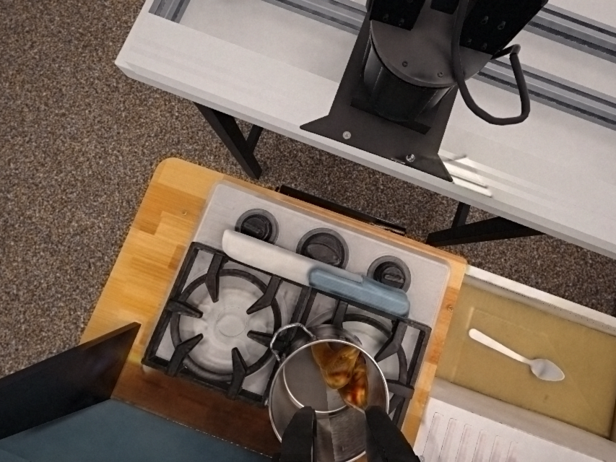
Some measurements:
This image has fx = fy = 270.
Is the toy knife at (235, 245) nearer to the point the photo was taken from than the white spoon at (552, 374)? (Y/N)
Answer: Y
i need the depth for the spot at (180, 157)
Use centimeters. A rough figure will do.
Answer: 89 cm
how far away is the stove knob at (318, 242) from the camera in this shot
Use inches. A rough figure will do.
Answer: 11 in
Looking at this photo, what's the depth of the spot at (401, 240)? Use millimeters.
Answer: 319 mm
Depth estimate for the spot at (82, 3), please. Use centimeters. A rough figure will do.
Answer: 95 cm
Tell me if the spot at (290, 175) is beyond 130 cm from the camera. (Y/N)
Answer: N
